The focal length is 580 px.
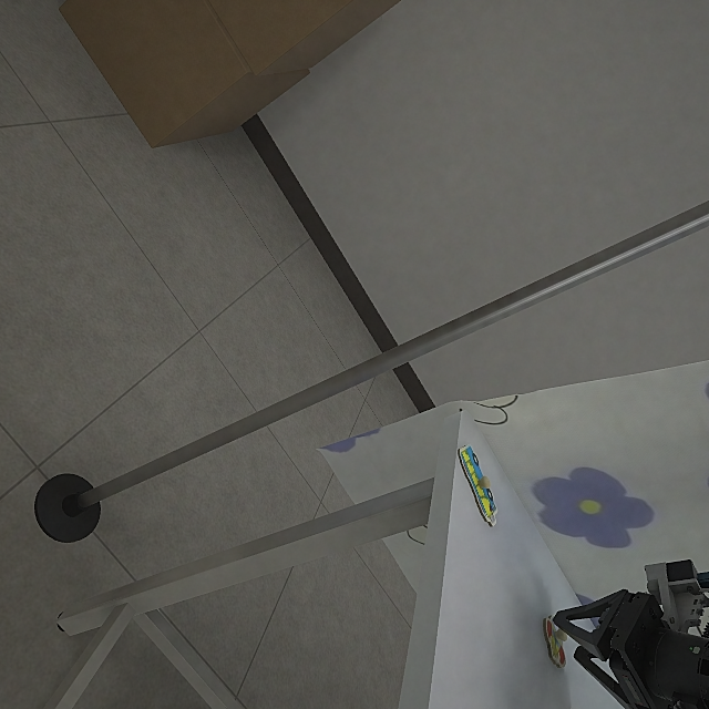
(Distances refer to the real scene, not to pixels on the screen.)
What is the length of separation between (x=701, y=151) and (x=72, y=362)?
2.027 meters

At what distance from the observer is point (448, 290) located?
235.5 cm

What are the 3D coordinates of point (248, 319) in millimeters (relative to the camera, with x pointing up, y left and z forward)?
(105, 319, 1742)

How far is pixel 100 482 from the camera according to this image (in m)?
1.087

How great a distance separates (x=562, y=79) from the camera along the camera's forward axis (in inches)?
76.63

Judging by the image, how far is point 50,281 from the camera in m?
1.177

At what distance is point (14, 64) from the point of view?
134.2 centimetres

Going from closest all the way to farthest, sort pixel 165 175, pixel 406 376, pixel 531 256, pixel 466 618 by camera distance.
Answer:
pixel 466 618
pixel 165 175
pixel 531 256
pixel 406 376

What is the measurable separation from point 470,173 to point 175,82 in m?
1.082

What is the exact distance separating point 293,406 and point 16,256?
722mm

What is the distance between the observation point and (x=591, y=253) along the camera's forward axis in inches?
85.19

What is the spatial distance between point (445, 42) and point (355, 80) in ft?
1.118

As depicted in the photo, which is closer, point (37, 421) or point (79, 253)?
point (37, 421)

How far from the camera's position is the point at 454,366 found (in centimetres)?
249.3

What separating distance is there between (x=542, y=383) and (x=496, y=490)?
6.225 feet

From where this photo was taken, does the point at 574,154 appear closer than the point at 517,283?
Yes

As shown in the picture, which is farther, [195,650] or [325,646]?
[325,646]

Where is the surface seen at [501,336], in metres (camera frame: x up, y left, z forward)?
(0.076, -0.607, 2.386)

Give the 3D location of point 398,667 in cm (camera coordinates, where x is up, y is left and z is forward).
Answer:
(-90.4, -12.6, 166.7)

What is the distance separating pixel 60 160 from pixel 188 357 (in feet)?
1.777

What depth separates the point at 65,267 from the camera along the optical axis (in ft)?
4.023

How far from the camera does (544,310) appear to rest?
229.8 cm

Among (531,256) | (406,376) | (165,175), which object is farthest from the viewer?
(406,376)
